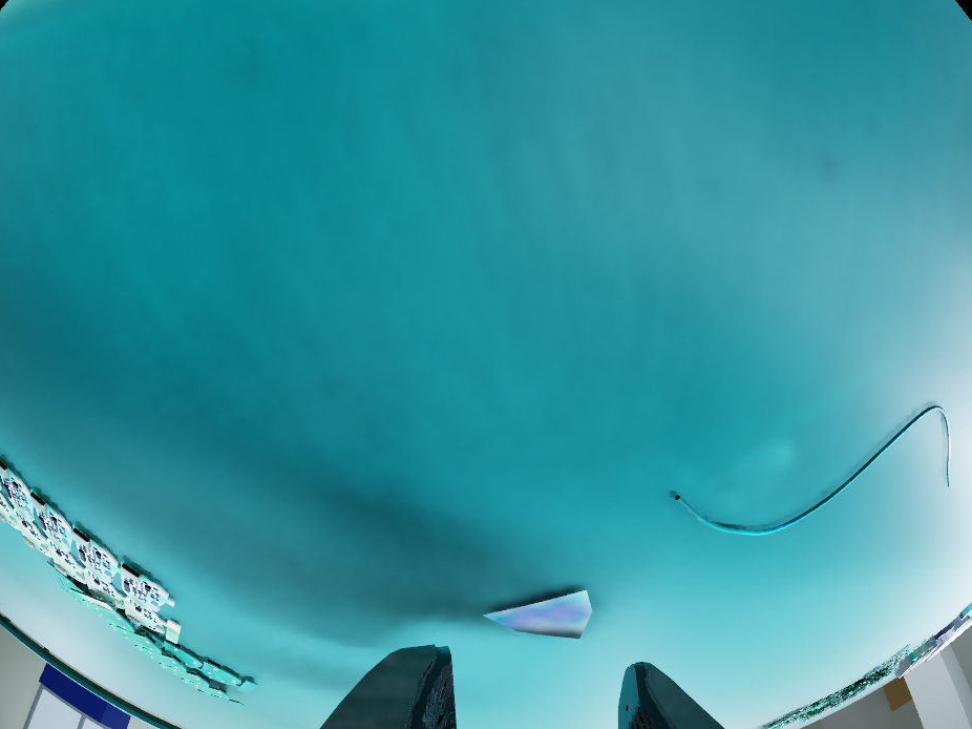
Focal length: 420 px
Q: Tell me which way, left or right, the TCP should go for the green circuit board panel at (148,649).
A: Left.
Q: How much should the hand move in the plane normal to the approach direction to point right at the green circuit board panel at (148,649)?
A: Left 17.9 cm and down 6.7 cm.
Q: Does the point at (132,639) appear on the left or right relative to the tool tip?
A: Left.
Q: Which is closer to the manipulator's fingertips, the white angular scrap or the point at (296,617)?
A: The white angular scrap.
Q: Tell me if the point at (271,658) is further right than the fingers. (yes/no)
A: No.
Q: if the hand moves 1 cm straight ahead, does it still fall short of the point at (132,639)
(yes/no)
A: Yes.
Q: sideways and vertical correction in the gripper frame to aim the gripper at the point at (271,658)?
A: Left 9.3 cm and down 3.8 cm.
